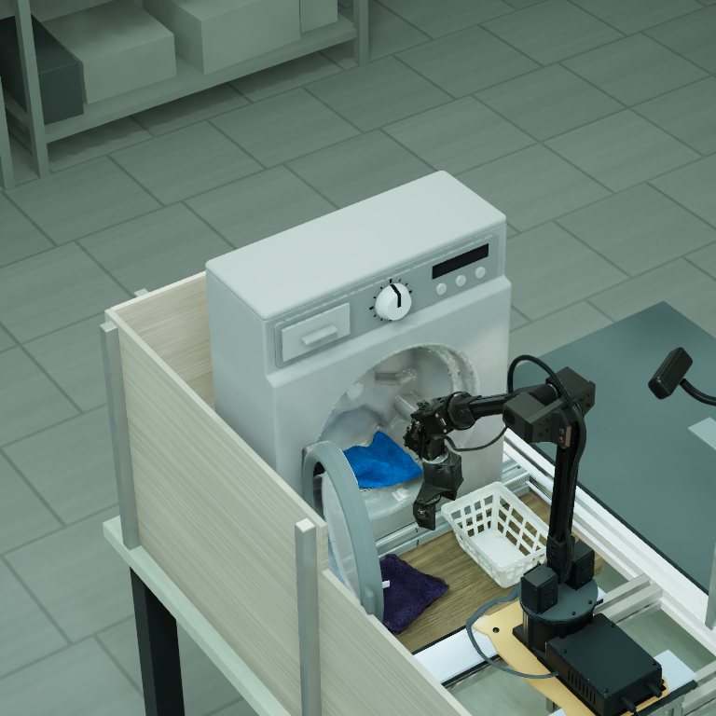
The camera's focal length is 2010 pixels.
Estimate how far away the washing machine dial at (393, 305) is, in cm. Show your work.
Actual size ≈ 4.8 cm
Edges: (393, 283), (393, 320)
Size in the image = 320 - 283 = 37 px
Distance from the camera = focal length × actual size / size in the image = 2010 × 4.8 / 37 = 260.8 cm
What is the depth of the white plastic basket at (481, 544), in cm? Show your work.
Actual size ≈ 10.5 cm
Edges: (470, 556), (523, 503)
Size in the image = √((523 - 470)² + (556 - 503)²) = 75 px
Distance from the camera = focal length × actual size / size in the image = 2010 × 10.5 / 75 = 281.4 cm
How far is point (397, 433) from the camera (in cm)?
282.2
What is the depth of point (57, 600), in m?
3.969
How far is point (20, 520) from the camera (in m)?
4.156
